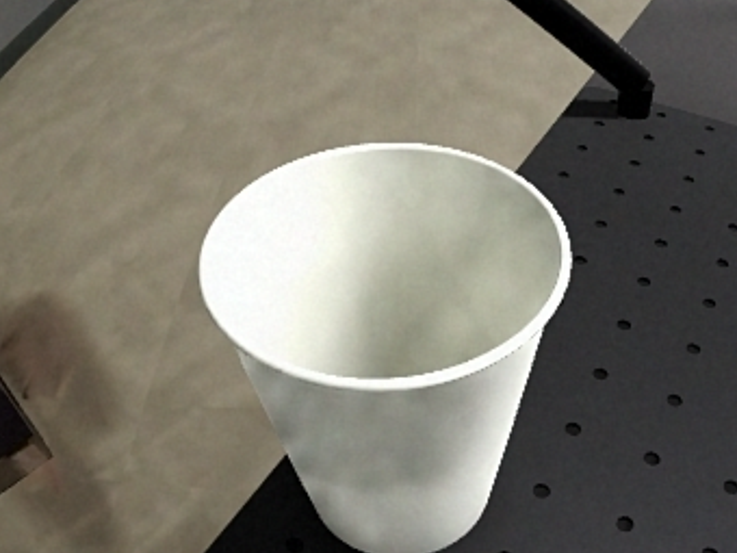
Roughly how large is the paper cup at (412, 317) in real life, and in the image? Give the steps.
Actual size ≈ 10.2 cm
Edges: (320, 151), (496, 470)
Apparent size = √((496 - 320)² + (470 - 151)²) = 364 px
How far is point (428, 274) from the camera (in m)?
0.23
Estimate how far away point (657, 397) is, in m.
0.27
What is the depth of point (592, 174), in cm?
38.6
